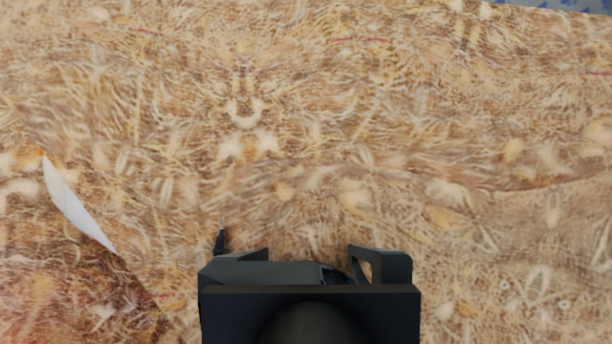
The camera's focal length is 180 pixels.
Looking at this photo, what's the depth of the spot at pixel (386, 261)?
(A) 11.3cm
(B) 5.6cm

(A) 11.3cm

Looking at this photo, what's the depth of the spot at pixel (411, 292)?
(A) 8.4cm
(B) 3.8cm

(A) 8.4cm

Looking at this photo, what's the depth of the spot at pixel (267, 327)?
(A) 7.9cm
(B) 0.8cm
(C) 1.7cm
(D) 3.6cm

(A) 7.9cm

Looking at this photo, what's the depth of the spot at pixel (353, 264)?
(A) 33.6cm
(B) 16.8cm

(B) 16.8cm

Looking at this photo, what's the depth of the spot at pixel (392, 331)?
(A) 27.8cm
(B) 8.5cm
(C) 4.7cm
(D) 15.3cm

(B) 8.5cm

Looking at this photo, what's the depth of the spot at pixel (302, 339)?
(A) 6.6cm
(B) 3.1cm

(A) 6.6cm

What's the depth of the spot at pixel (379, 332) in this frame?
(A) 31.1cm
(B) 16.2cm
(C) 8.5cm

(C) 8.5cm

